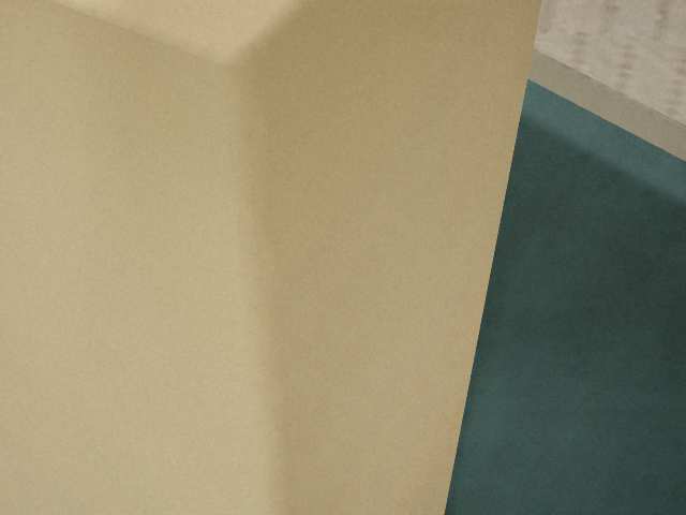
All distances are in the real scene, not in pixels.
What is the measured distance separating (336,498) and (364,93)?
0.20 metres

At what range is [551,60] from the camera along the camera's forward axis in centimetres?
91.9

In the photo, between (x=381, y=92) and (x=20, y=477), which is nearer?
(x=381, y=92)

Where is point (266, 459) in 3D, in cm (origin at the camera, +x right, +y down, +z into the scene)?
(-2.4, 6.3, 31.1)

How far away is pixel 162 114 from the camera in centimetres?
21.9

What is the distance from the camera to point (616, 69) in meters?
0.88

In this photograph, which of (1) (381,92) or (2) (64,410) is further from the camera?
(2) (64,410)

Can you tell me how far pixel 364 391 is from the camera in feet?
1.23

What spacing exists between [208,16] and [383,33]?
0.207 ft

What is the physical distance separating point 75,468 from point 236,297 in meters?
0.19

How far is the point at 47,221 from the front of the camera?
27.8 cm

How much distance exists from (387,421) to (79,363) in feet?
0.48

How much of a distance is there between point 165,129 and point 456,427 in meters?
0.41

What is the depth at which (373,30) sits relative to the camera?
9.75 inches

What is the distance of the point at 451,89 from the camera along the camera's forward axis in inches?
12.80

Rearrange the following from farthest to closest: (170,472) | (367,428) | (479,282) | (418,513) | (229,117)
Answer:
1. (418,513)
2. (479,282)
3. (367,428)
4. (170,472)
5. (229,117)

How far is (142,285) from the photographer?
10.84 inches

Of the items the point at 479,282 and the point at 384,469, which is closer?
the point at 384,469

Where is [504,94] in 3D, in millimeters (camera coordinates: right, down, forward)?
(63, -63, 389)

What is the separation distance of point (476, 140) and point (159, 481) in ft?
0.57

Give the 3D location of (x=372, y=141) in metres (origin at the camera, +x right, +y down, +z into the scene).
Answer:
(0.008, -0.032, 0.277)

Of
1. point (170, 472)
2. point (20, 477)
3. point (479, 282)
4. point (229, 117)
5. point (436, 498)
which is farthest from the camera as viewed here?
point (436, 498)

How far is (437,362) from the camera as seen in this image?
18.67 inches
